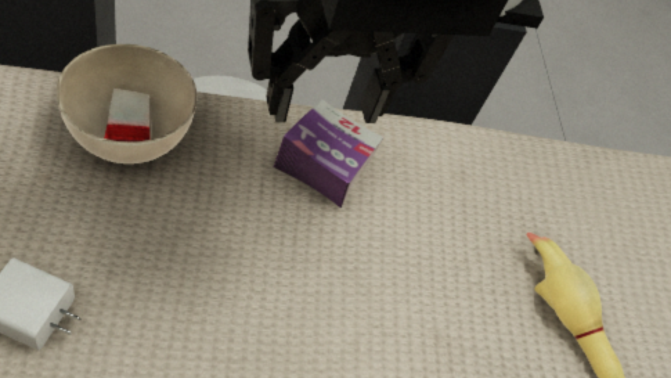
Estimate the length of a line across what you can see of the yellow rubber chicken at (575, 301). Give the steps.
Actual size ≈ 13.2 cm
Edges: (526, 234), (621, 364)
Apparent size = √((621 − 526)² + (364 − 234)²) = 161 px
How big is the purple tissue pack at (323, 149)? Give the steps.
Actual size ≈ 7.2 cm
Edges: (290, 128), (361, 173)
Apparent size = √((361 − 290)² + (173 − 128)²) = 84 px
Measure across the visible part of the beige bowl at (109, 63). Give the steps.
Actual size ≈ 11.4 cm
Edges: (58, 103), (196, 103)
Apparent size = 196 − 58 = 138 px
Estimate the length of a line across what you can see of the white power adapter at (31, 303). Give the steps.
Actual size ≈ 5.2 cm
Edges: (15, 340), (46, 272)
Apparent size = √((46 − 15)² + (340 − 272)²) = 75 px
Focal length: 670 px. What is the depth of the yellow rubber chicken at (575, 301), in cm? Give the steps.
Depth = focal length × actual size / apparent size = 670 × 13.2 / 161 = 54.9 cm
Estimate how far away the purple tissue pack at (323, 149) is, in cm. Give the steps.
Depth = focal length × actual size / apparent size = 670 × 7.2 / 84 = 57.4 cm
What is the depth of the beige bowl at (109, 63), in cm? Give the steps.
Depth = focal length × actual size / apparent size = 670 × 11.4 / 138 = 55.3 cm
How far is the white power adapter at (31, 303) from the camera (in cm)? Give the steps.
Depth = focal length × actual size / apparent size = 670 × 5.2 / 75 = 46.5 cm
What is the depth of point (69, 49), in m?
0.826
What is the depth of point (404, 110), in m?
0.903
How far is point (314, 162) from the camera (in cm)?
57.7
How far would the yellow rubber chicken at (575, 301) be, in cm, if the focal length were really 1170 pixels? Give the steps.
Depth = focal length × actual size / apparent size = 1170 × 13.2 / 161 = 95.9 cm
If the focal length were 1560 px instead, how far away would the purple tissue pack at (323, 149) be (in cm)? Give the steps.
Depth = focal length × actual size / apparent size = 1560 × 7.2 / 84 = 133.7 cm
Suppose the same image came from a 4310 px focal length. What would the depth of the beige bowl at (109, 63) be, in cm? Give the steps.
Depth = focal length × actual size / apparent size = 4310 × 11.4 / 138 = 356.0 cm
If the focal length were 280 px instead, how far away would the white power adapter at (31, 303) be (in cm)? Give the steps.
Depth = focal length × actual size / apparent size = 280 × 5.2 / 75 = 19.4 cm
